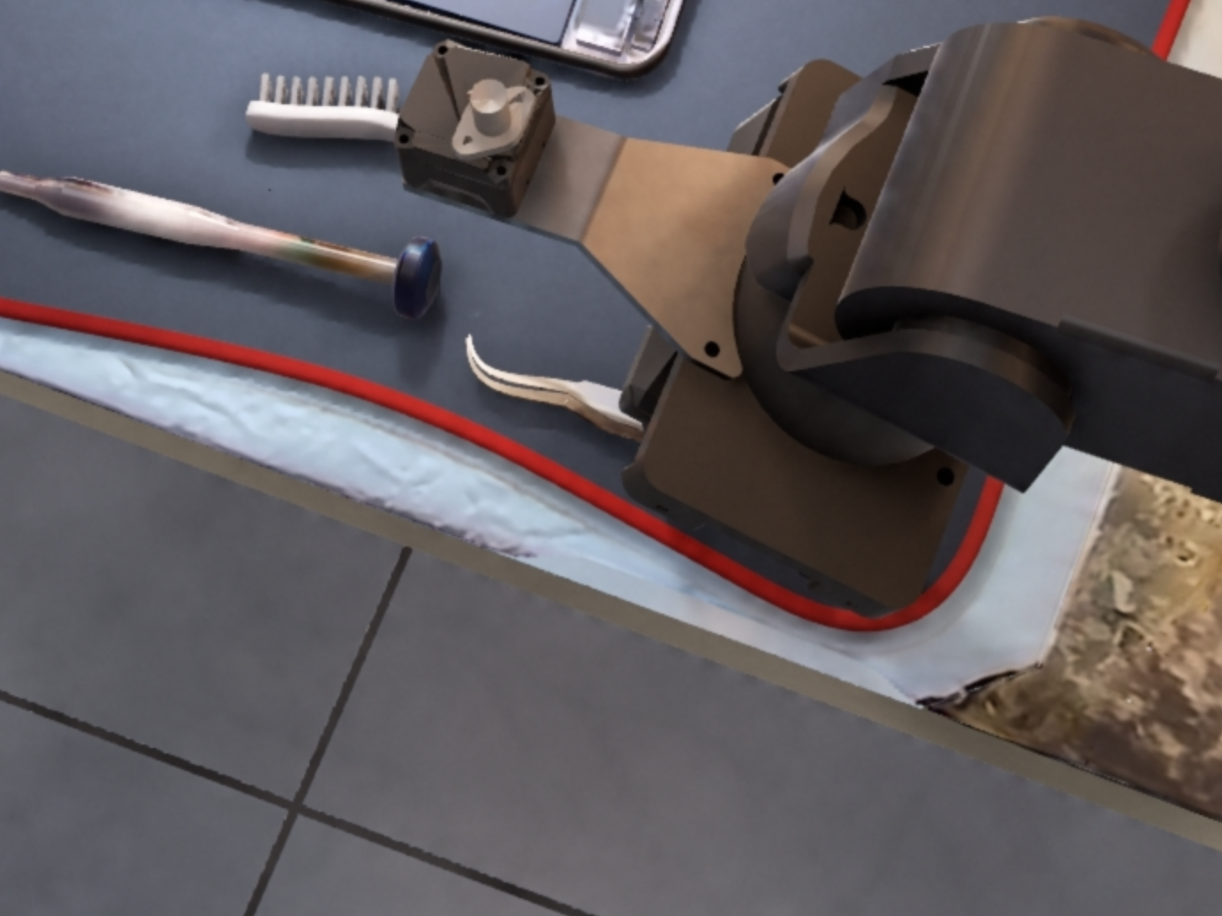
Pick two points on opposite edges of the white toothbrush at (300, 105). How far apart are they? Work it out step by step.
Physical size ~ 3.5 cm
Opposite edges: (249, 103), (395, 109)
Size in pixels = sqrt((395 - 249)**2 + (109 - 103)**2) = 146 px
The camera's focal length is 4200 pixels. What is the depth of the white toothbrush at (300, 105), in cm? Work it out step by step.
Distance = focal length * physical size / size in pixels = 4200 * 3.5 / 146 = 100.7 cm
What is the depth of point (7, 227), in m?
0.991
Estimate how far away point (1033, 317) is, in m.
0.753
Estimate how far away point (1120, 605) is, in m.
0.946
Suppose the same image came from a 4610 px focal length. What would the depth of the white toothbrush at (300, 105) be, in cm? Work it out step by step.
Distance = focal length * physical size / size in pixels = 4610 * 3.5 / 146 = 110.5 cm
